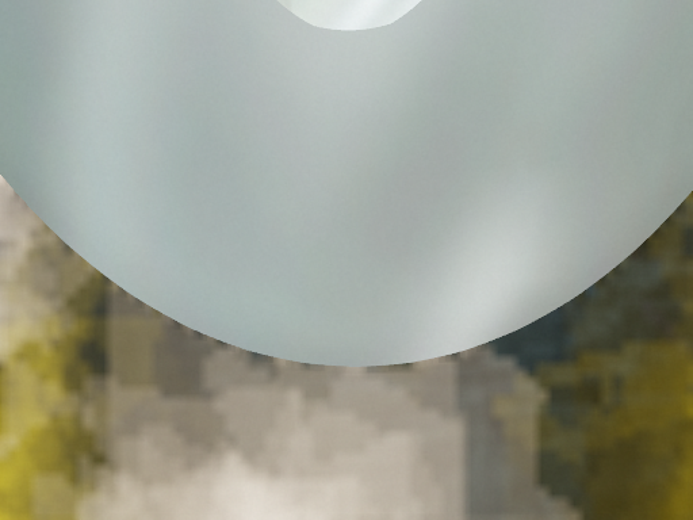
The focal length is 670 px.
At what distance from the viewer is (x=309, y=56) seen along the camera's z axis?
1.7 centimetres

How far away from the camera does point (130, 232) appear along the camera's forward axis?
0.068ft

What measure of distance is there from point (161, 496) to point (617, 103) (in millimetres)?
18

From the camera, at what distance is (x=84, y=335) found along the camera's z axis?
18mm

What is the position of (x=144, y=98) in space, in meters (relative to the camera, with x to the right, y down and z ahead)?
(-0.006, -0.004, 0.018)

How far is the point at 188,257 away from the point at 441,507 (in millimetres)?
11

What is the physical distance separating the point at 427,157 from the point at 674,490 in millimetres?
14

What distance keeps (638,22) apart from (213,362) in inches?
0.57

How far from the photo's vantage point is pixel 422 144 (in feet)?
0.061

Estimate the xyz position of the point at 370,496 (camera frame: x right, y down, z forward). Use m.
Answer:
(0.001, 0.007, 0.020)

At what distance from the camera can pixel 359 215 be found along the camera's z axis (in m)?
0.020

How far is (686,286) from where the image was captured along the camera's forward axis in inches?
0.69

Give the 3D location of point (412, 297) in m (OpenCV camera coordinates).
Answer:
(0.002, 0.001, 0.021)

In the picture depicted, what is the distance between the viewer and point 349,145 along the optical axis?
1.9 cm

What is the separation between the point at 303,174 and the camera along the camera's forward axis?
0.063ft

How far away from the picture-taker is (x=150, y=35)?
0.057 feet
